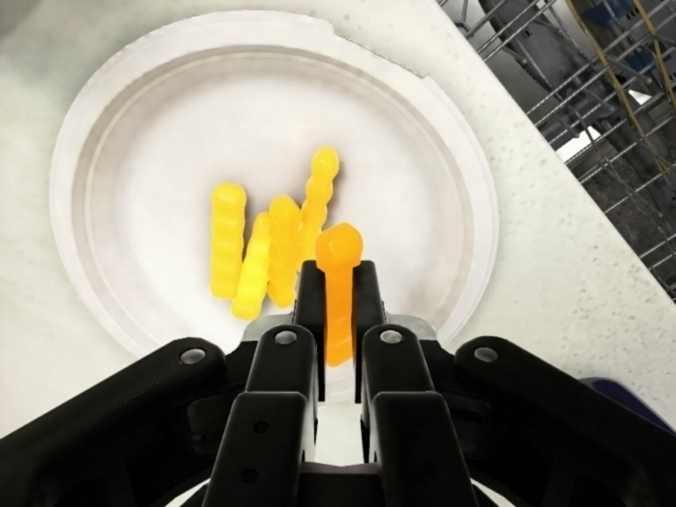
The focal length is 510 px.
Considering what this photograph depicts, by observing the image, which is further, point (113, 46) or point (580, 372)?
point (580, 372)

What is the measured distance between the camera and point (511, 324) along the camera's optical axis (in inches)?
9.54

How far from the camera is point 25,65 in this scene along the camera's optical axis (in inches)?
7.37

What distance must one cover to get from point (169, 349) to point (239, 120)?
115 millimetres

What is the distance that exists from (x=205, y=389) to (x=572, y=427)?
0.07 metres

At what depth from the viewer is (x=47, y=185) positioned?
0.692 ft

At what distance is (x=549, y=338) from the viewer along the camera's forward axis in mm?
246

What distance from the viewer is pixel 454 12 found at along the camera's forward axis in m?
0.79

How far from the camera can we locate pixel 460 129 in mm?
177

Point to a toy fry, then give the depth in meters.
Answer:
(251, 285), 0.221 meters

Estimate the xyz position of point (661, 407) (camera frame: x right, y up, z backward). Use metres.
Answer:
(0.169, -0.080, -0.267)

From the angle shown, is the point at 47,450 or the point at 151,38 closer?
the point at 47,450

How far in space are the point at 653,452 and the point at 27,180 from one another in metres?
0.23

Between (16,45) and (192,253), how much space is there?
0.325 ft

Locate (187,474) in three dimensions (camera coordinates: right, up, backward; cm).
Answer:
(-3.0, -4.4, -10.2)

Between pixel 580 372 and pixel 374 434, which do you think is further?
pixel 580 372

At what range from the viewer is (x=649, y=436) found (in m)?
0.08

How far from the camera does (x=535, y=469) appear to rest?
0.10m
